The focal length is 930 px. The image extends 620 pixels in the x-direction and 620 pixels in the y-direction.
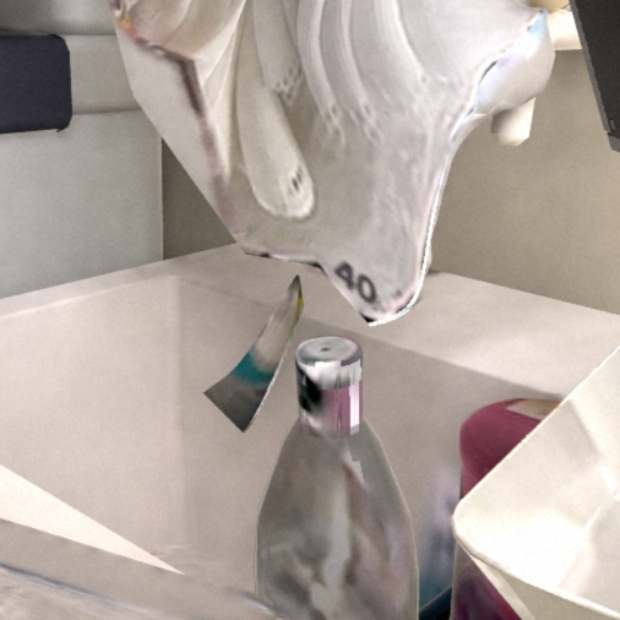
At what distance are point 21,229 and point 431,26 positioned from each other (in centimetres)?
40.8

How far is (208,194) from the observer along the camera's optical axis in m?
0.536

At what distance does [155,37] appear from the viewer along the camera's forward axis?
592 millimetres

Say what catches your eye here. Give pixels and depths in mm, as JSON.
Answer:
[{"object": "clear bottle", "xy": [353, 589], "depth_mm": 414}]

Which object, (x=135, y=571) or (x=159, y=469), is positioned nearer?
(x=135, y=571)

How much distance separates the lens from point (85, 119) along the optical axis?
30.11 inches

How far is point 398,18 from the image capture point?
478mm

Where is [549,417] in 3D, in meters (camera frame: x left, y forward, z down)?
(-0.096, 0.373, 0.043)

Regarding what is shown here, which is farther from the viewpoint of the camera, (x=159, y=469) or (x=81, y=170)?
(x=81, y=170)

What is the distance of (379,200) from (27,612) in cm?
26.7

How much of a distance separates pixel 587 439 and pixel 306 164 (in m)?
0.212

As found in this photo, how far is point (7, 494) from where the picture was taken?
1.668 ft

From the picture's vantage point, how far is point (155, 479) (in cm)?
71.4

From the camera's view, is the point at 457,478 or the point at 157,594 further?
the point at 457,478

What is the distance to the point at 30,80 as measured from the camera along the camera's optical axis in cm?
70.8

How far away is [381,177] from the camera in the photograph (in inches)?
18.68

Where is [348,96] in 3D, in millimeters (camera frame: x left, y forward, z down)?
(-20, 480, -110)

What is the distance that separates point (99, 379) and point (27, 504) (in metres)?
0.164
